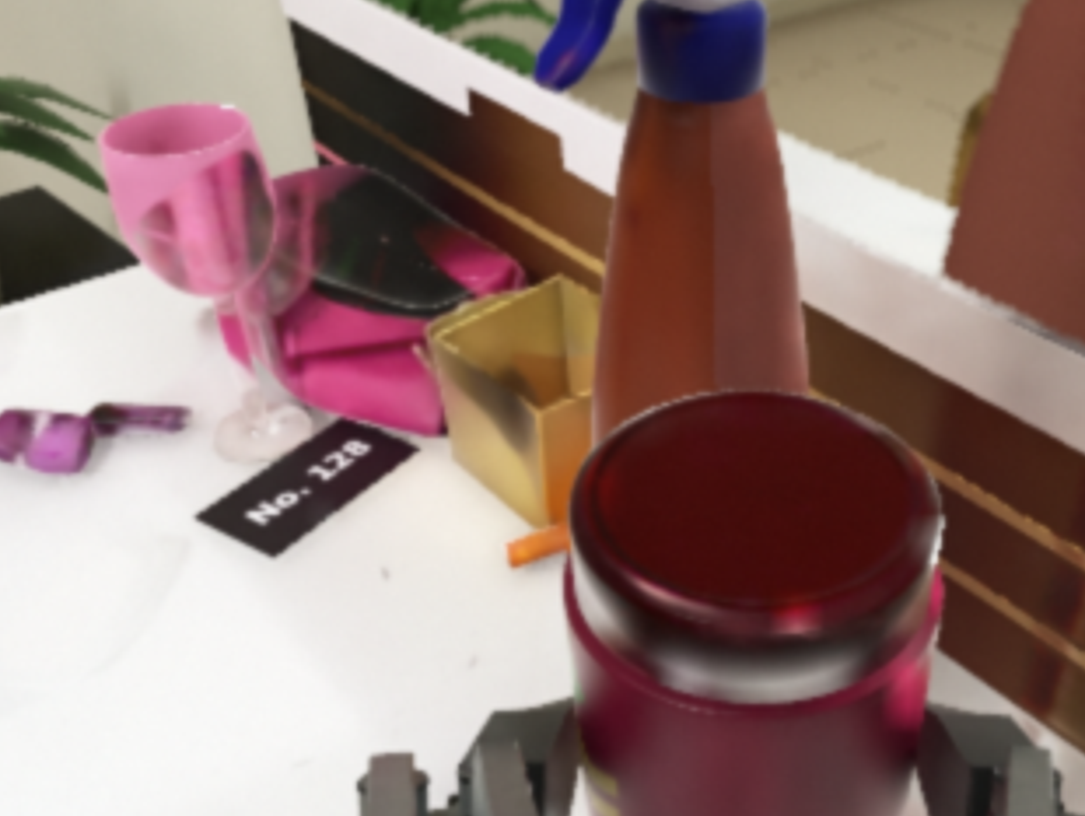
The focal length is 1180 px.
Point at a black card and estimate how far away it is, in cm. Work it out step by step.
Location: (292, 499)
Edge pixels: (231, 539), (387, 434)
Size in the image = √((387 − 231)² + (539 − 434)²) = 188 px
Physical size ≈ 8.4 cm
Depth = focal length × physical size / size in the image = 1180 × 8.4 / 188 = 52.7 cm
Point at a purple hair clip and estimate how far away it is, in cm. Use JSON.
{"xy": [68, 432], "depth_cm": 51.2}
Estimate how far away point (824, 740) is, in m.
0.175
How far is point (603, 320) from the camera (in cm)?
31.3
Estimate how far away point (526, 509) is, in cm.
48.1
